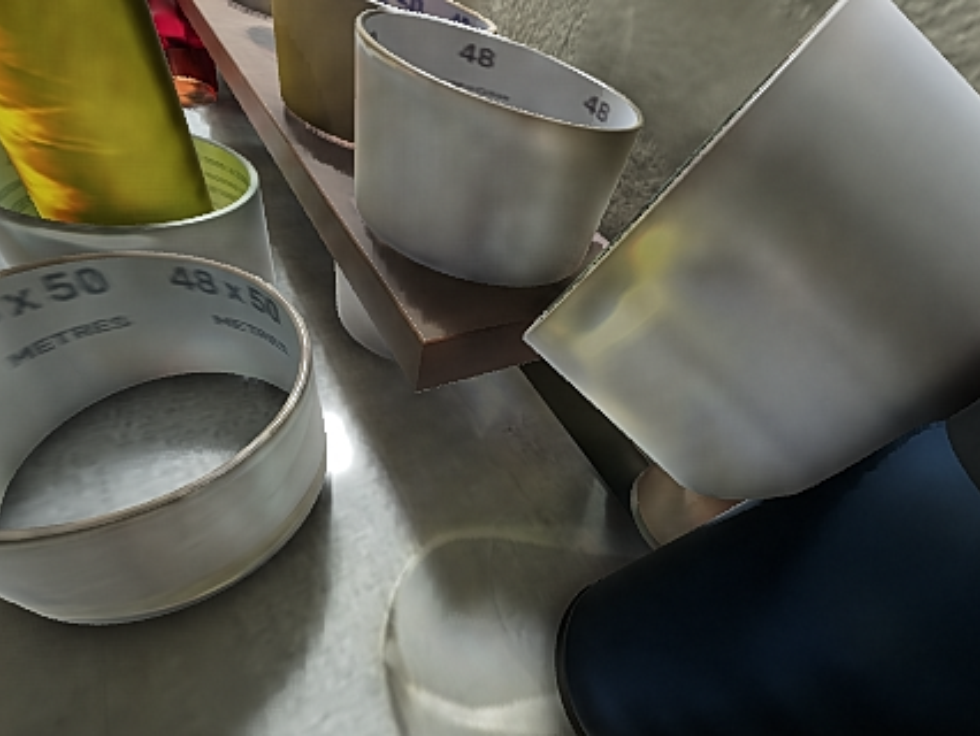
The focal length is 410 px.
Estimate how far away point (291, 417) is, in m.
0.10
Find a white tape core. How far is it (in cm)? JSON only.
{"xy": [472, 150], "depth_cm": 9.3}
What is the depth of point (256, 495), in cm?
9.5
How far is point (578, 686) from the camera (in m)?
0.11
